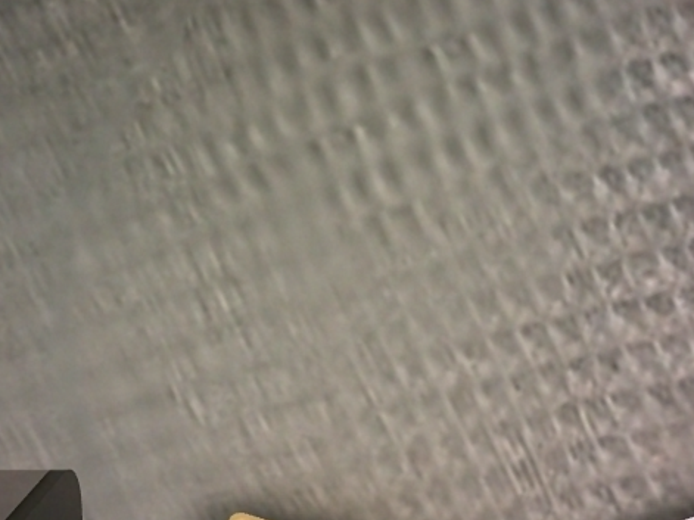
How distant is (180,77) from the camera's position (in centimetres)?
27.0

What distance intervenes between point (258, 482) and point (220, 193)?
72 mm

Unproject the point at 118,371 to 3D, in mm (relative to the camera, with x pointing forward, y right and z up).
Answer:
(282, -56, -27)

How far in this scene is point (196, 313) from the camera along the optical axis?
27.9 centimetres

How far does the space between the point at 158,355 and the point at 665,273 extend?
0.408ft

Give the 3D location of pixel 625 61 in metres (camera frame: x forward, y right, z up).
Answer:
(0.265, 0.065, 0.046)

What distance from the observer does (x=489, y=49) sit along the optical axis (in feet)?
0.872

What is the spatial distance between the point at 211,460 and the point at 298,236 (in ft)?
0.198

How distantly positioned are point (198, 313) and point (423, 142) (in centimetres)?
6.8

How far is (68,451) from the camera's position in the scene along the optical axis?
0.937 ft

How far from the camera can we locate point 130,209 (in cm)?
27.6

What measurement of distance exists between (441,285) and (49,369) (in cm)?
9.8

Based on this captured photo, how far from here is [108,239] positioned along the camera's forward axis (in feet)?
0.909

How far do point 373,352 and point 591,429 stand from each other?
0.187 ft

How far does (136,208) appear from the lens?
27.5 centimetres

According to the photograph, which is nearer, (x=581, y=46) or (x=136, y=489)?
(x=581, y=46)

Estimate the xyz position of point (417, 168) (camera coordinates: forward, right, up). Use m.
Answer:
(0.271, 0.017, 0.022)

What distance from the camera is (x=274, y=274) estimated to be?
27.6cm

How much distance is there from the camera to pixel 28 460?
0.940ft
